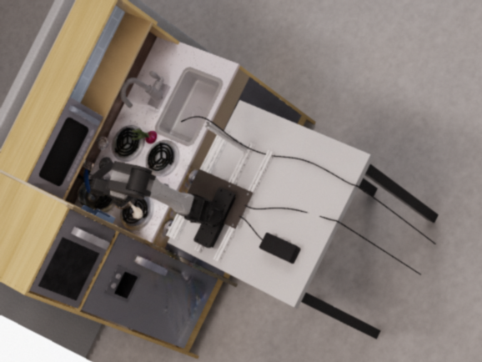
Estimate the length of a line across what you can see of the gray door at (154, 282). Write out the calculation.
True size ≈ 28.7 cm
Endpoints: (132, 329), (168, 255)
Apparent size = √((168 - 132)² + (329 - 255)²) = 82 px
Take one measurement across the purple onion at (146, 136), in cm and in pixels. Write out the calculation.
True size ≈ 8.6 cm
Endpoints: (132, 134), (156, 138)
Apparent size = √((156 - 132)² + (138 - 134)²) = 24 px
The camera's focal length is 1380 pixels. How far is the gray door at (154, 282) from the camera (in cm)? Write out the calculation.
Depth = focal length · true size / apparent size = 1380 · 28.7 / 82 = 483.0 cm
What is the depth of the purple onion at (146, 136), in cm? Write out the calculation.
Depth = focal length · true size / apparent size = 1380 · 8.6 / 24 = 494.5 cm
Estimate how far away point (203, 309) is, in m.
5.161
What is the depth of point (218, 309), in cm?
525.4
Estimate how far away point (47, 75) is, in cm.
457.9
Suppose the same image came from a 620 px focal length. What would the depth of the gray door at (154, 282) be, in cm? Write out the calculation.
Depth = focal length · true size / apparent size = 620 · 28.7 / 82 = 217.0 cm
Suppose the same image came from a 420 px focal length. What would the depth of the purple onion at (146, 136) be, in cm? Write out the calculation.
Depth = focal length · true size / apparent size = 420 · 8.6 / 24 = 150.5 cm
